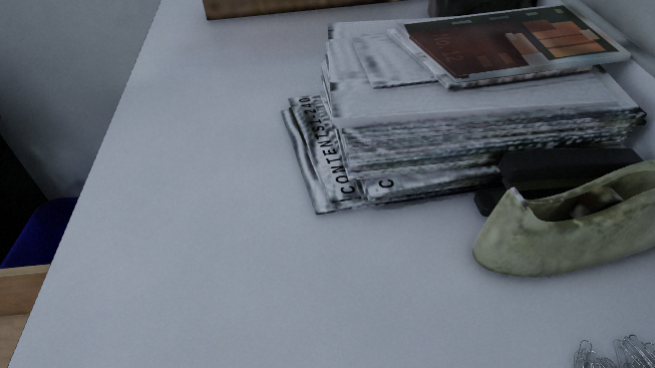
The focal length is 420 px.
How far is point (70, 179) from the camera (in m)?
1.49
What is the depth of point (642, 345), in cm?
33.2
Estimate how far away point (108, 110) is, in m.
1.30
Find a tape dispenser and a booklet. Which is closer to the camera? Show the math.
Tape dispenser: pixel (530, 241), depth ≈ 35.1 cm
Booklet: pixel (554, 42), depth ≈ 44.5 cm
Comparison: 35.1 < 44.5
Closer: tape dispenser
